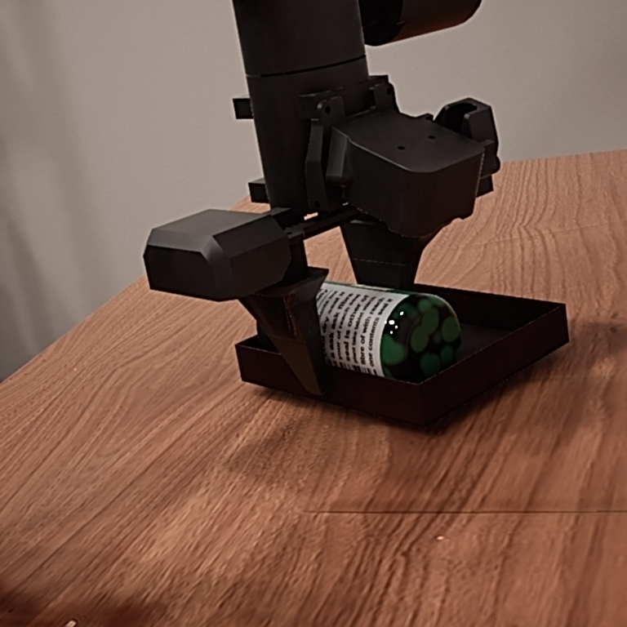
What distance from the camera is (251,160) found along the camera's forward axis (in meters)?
2.082

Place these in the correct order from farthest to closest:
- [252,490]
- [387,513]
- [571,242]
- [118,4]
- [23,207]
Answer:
1. [23,207]
2. [118,4]
3. [571,242]
4. [252,490]
5. [387,513]

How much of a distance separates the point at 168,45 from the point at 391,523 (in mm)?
1738

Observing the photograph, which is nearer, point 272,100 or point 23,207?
point 272,100

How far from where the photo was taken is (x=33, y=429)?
1.966ft

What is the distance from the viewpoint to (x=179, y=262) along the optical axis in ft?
1.559

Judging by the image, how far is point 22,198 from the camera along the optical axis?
2247mm

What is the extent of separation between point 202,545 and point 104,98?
1.785 metres

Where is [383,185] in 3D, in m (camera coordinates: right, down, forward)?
(0.030, -0.054, 0.469)

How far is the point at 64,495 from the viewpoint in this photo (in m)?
0.514

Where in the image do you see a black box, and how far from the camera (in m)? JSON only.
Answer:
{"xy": [500, 330], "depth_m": 0.600}

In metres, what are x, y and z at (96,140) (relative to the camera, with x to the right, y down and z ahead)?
(-0.424, -0.339, 2.156)

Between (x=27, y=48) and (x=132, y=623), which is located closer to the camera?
(x=132, y=623)

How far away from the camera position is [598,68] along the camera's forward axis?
185.5 cm

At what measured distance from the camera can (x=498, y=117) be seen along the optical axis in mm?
1929

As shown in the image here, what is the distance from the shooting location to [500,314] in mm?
598

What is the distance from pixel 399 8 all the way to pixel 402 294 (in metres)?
0.133

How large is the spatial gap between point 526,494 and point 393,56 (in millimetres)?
1590
